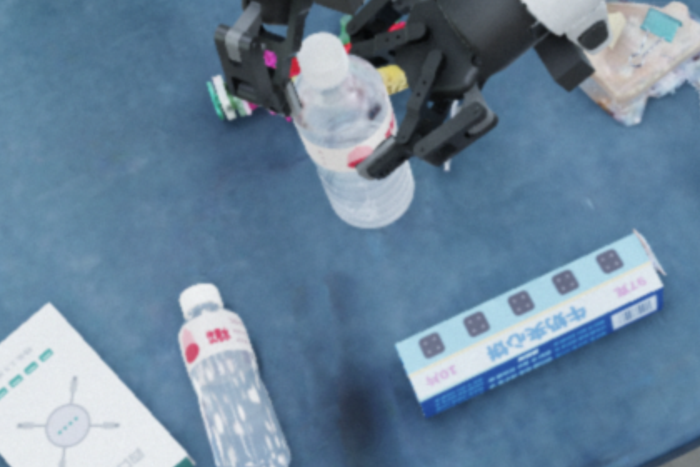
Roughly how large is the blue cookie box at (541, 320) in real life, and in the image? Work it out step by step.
Actual span ≈ 21.5 cm
Opposite edges: (411, 383), (659, 263)
Apparent span = √((659 − 411)² + (383 − 263)²) = 276 px
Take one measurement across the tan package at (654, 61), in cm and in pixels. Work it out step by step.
Actual span ≈ 12.1 cm
Opposite edges: (629, 126), (679, 1)
Apparent span = √((679 − 629)² + (126 − 1)²) = 135 px
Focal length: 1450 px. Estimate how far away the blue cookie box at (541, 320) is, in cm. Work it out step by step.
Depth = focal length × actual span / apparent span = 1450 × 21.5 / 276 = 113.0 cm
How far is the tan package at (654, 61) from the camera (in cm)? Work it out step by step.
Depth = focal length × actual span / apparent span = 1450 × 12.1 / 135 = 130.0 cm
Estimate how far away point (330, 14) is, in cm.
131.6
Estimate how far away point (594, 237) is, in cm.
119.7
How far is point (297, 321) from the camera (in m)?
1.203
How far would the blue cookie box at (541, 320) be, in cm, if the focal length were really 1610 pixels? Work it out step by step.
Depth = focal length × actual span / apparent span = 1610 × 21.5 / 276 = 125.4 cm
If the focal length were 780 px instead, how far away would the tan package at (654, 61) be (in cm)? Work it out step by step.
Depth = focal length × actual span / apparent span = 780 × 12.1 / 135 = 69.9 cm
